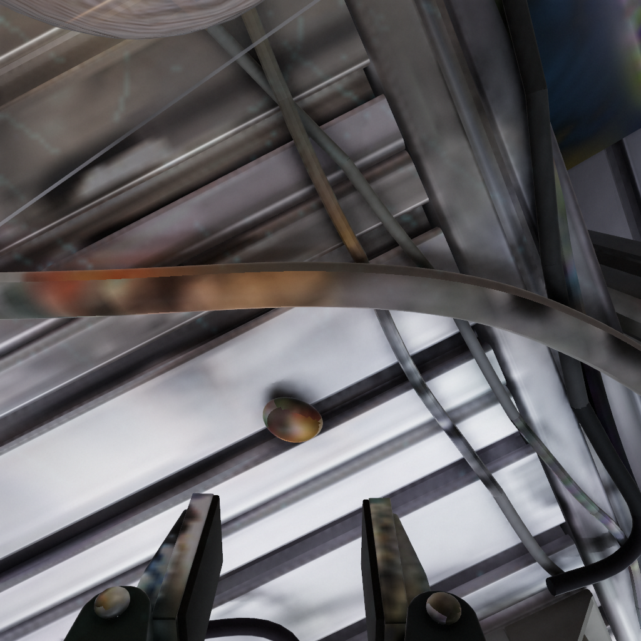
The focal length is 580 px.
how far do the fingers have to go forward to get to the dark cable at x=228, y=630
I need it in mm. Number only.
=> 23
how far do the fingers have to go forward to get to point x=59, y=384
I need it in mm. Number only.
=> 34
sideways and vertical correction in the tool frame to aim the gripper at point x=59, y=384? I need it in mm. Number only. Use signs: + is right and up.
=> [-69, 22]
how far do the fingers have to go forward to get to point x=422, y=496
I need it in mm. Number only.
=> 45
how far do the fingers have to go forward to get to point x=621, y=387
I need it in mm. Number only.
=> 50
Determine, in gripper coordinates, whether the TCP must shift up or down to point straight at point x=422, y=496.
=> down
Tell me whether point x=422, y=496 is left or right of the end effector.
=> right
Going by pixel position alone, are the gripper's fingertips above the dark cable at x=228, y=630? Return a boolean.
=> True
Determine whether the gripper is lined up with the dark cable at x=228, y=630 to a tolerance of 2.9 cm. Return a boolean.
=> False
